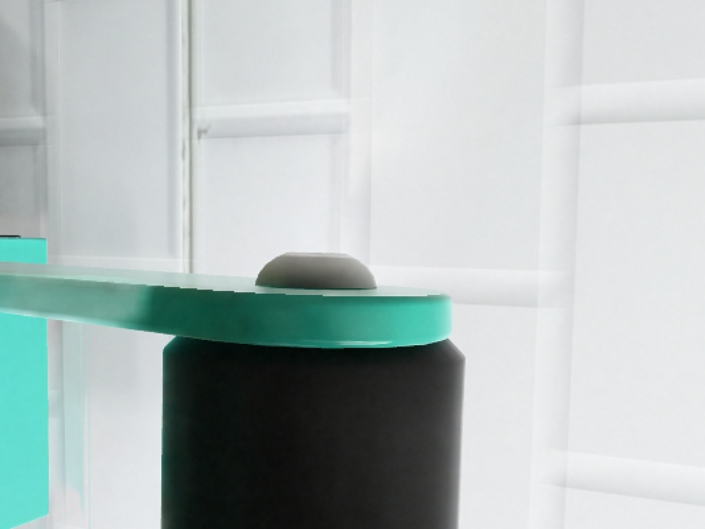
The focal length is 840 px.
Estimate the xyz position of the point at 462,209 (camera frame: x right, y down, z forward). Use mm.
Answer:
(48, -24, 376)

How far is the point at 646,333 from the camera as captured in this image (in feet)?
1.15

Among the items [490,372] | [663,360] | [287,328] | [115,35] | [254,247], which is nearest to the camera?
[287,328]

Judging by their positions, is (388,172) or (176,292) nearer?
(176,292)

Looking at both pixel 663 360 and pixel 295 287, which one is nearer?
pixel 295 287

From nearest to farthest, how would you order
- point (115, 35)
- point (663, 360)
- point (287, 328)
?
1. point (287, 328)
2. point (663, 360)
3. point (115, 35)

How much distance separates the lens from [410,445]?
65mm

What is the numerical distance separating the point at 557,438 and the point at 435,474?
0.31 metres

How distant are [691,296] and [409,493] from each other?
30.7 cm

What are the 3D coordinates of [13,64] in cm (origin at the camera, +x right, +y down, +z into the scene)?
(-19.0, -11.2, 46.6)

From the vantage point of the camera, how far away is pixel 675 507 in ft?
1.14

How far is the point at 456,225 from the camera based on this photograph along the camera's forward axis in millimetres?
377

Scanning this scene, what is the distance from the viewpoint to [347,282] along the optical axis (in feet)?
0.23

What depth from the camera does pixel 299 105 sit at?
0.40 m

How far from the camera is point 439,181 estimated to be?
379 mm

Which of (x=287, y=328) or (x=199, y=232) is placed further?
(x=199, y=232)

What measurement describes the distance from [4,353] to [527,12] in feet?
0.82

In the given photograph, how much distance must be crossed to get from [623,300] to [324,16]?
0.611 feet

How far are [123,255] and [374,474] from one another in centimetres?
40.0

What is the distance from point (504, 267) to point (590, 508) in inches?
4.29

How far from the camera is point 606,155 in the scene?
1.158 feet

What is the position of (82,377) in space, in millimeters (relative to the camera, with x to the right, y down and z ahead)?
(-150, 63, 456)

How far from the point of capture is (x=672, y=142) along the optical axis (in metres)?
0.34
